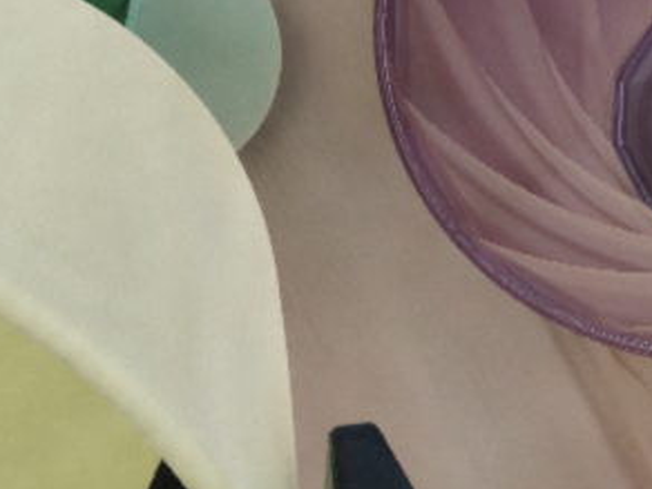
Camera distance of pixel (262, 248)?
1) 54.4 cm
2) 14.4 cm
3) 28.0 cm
2
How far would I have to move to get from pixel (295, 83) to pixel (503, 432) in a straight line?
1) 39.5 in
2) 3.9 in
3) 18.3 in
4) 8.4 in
2
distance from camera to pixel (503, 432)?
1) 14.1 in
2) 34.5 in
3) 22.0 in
1
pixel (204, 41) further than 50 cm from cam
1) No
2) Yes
1
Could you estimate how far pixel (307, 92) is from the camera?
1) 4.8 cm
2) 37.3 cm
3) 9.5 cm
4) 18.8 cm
2
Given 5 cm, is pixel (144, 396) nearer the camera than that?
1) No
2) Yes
1
